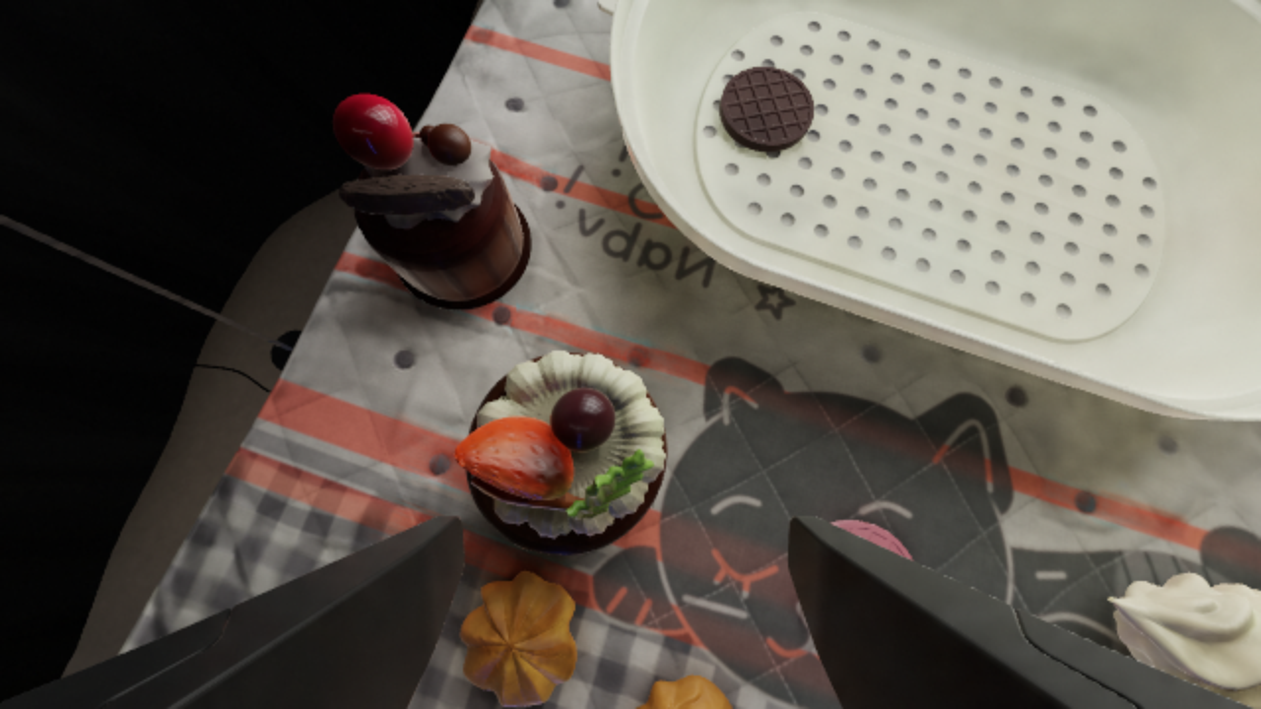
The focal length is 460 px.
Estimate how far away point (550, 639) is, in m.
0.17
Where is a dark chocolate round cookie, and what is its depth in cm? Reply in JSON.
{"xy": [777, 105], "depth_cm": 22.0}
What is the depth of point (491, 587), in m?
0.17
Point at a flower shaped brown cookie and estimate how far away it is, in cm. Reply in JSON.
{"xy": [519, 654], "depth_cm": 16.0}
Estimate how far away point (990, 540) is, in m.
0.19
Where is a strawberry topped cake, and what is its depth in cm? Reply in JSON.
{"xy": [548, 428], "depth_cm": 13.1}
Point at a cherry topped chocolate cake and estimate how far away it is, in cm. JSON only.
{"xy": [464, 257], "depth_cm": 16.8}
